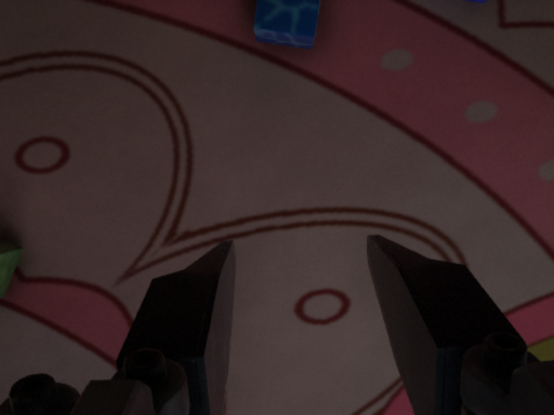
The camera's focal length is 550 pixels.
What's the depth of pixel x=215, y=288 in this frame? Tell me briefly.
About 9.7 centimeters from the camera.

Depth ordering question: pixel x=172, y=411 in front of pixel x=438, y=292 relative to the camera? Write 1 for yes and 0 for no.
1

How far away does pixel x=209, y=333 sit from the point where this was shot? Tell me briefly.
About 8.5 centimeters.

Estimate depth: pixel x=206, y=364. Tell me briefly.
Somewhere near 7.9 centimeters.

Can you tell how far pixel x=67, y=397 is from the camera? Tell me briefly.
6.9 centimeters or so.

Checking: how far is pixel x=418, y=400 from pixel x=209, y=333? Tell me briefly.
Best guess: 3.6 centimeters.

